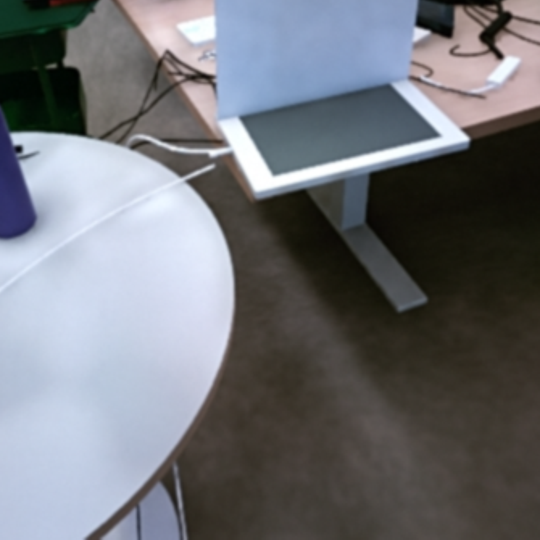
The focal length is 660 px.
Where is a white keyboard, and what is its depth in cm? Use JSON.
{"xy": [203, 34], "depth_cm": 142.3}
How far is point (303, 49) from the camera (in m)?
1.127
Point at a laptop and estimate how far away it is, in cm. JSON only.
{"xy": [326, 33], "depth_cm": 112.4}
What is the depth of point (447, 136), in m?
1.067
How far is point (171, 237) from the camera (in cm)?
95.1
